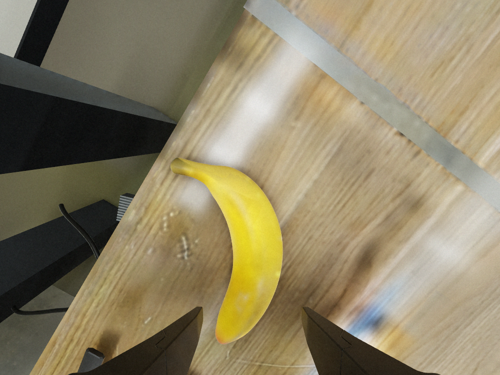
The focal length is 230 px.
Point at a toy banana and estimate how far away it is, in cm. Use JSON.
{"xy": [254, 291], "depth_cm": 16.3}
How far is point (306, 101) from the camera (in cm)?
17.5
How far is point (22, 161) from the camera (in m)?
0.364
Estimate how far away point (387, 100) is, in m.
0.175
